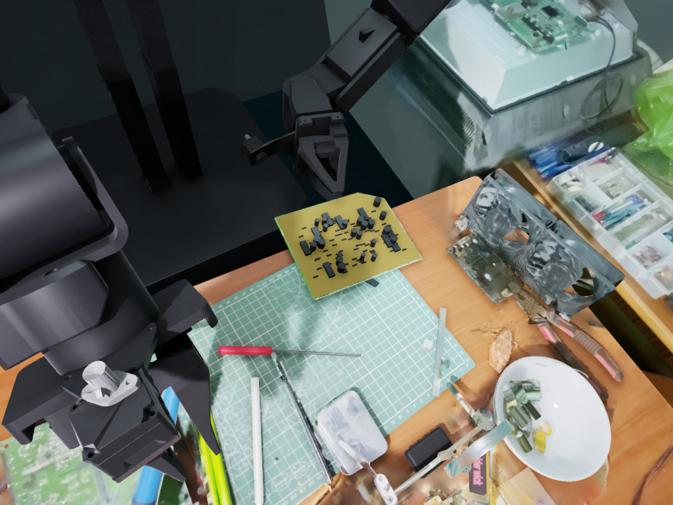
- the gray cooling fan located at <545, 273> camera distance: 495 millimeters
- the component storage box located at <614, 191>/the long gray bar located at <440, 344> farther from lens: the component storage box
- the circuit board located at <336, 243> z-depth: 520 millimeters
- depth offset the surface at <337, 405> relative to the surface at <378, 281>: -91 millimeters
